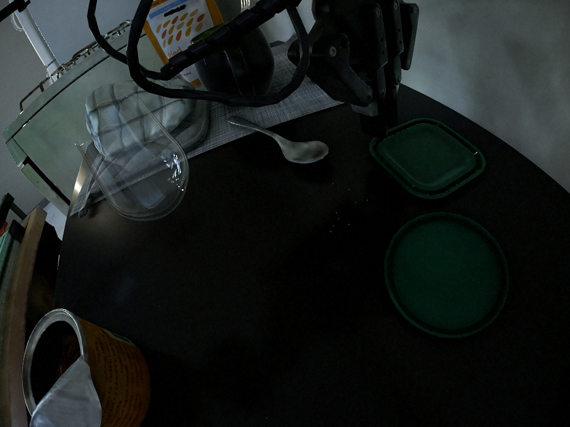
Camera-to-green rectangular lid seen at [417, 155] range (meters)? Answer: 0.210
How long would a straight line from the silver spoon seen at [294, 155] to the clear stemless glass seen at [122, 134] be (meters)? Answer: 0.152
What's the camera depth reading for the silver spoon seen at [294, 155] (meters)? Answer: 0.249
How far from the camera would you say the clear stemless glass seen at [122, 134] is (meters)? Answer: 0.169
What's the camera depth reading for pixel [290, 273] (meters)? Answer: 0.179
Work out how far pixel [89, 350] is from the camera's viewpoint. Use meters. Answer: 0.111
